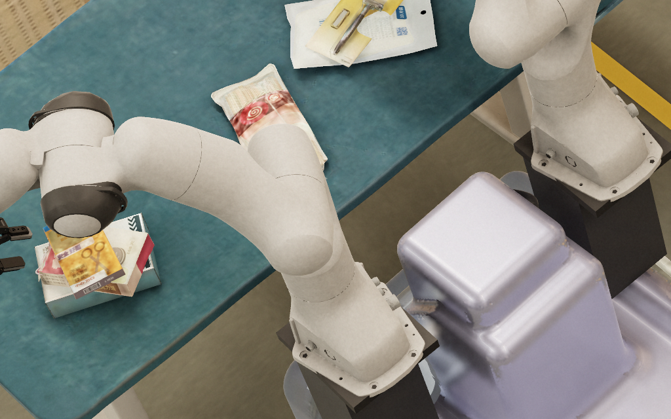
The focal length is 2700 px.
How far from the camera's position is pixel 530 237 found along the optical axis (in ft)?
13.89

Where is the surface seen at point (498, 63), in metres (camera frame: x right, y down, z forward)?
(0.246, -0.220, 4.062)

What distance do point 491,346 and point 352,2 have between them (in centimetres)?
72.2

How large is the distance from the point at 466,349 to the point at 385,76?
0.53 metres

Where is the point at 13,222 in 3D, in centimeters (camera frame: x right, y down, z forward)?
(-54.2, 2.3, 454.0)

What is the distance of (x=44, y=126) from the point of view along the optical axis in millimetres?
3859

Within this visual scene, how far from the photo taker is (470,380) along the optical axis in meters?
4.38

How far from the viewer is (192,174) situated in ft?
12.58

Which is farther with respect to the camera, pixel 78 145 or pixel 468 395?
pixel 468 395

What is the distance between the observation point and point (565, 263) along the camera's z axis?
4275 mm

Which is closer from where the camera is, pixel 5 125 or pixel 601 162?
pixel 601 162

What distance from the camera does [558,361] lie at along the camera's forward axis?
14.194 feet

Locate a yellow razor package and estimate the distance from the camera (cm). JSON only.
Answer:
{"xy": [344, 31], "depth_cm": 456.3}

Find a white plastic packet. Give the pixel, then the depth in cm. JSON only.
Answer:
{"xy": [382, 27], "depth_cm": 457.0}

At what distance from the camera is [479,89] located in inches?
176.23

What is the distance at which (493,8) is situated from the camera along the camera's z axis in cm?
403.2

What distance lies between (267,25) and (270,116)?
0.24m

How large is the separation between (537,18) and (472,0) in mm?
565
